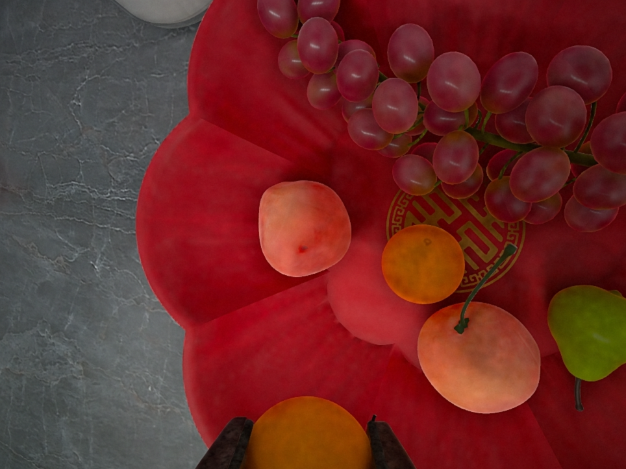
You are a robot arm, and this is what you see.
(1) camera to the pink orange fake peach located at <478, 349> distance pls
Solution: The pink orange fake peach located at <478, 349> is at a depth of 12.0 centimetres.
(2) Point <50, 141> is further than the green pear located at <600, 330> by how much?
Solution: How much farther point <50, 141> is than the green pear located at <600, 330> from the camera: 9.8 centimetres.
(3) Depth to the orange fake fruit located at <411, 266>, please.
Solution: Measured from the camera, the orange fake fruit located at <411, 266> is 13.0 centimetres away.
